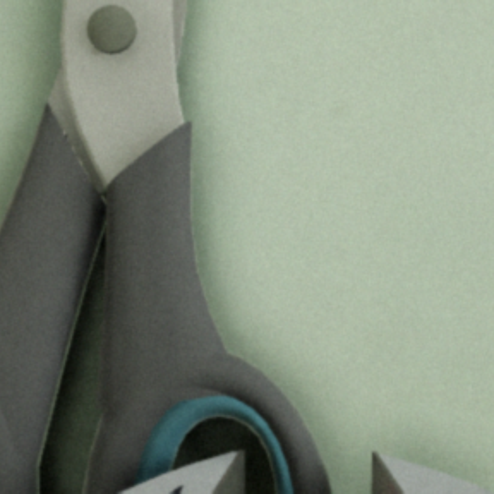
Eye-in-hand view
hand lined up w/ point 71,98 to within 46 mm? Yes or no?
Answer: No.
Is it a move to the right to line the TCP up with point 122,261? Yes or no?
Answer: No.
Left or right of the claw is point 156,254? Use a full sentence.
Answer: To line up with point 156,254, the gripper must shift left.
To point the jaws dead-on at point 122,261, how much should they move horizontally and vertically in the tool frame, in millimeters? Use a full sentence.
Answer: Aligning the claw with point 122,261 in the gripper's own frame takes 28 mm left and 39 mm up.
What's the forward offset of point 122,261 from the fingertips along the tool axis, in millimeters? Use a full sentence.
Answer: Along the gripper's pointing direction, point 122,261 lies ahead of the fingertips by 9 mm.
